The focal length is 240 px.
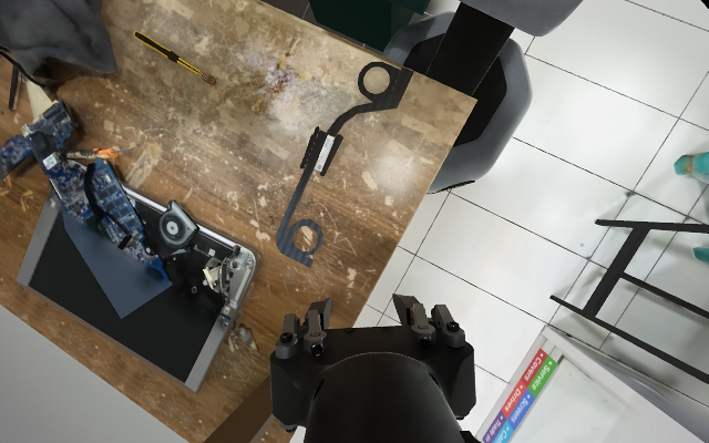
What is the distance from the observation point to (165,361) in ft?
1.141

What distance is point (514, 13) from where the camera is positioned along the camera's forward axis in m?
0.261

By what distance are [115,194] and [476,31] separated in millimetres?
737

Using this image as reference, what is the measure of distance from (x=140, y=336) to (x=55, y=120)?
329 mm

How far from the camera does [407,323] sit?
0.168m

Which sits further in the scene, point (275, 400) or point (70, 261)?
point (70, 261)

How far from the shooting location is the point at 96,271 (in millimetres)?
352

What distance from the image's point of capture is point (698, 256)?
86.3cm

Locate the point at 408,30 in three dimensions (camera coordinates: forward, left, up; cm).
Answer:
(74.8, -16.5, 58.8)

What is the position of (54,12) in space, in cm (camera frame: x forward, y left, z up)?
(32.0, 39.5, 27.5)

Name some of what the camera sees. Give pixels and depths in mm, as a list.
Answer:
- laptop blower fan (174, 219): 324 mm
- blue laptop motherboard (98, 219): 346 mm
- black laptop chassis (197, 310): 337 mm

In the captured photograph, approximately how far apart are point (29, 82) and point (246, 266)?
0.440 metres

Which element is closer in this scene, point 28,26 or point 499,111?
point 28,26

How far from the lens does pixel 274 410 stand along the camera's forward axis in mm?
105

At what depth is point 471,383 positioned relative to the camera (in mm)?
105

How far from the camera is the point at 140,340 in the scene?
1.153 ft

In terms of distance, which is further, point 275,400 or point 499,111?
point 499,111

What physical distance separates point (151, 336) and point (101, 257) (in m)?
0.134
